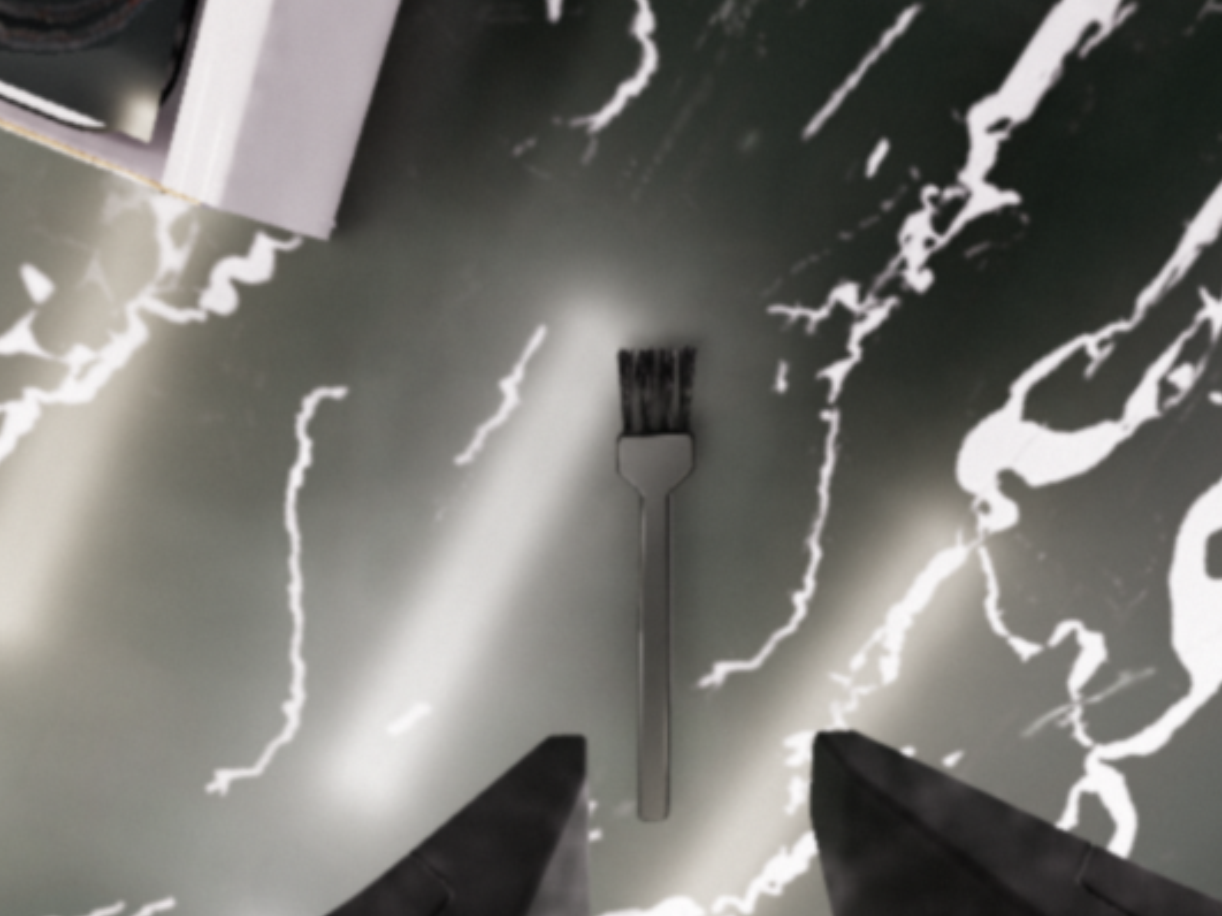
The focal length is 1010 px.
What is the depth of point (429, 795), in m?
0.179
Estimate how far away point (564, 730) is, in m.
0.176
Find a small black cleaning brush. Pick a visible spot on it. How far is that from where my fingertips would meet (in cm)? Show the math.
Where the fingertips would meet: at (699, 781), depth ≈ 10.9 cm
Small black cleaning brush: at (668, 466), depth ≈ 15.8 cm
Ahead = object depth - fingertip depth = 15.8 - 10.9 = 4.9 cm
Right of the fingertips ≈ 0.2 cm
Down from the fingertips ≈ -4.1 cm
Total distance = sqrt(ahead^2 + right^2 + down^2) = sqrt(4.9^2 + 0.2^2 + (-4.1)^2) = 6.4 cm
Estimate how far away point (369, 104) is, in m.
0.144
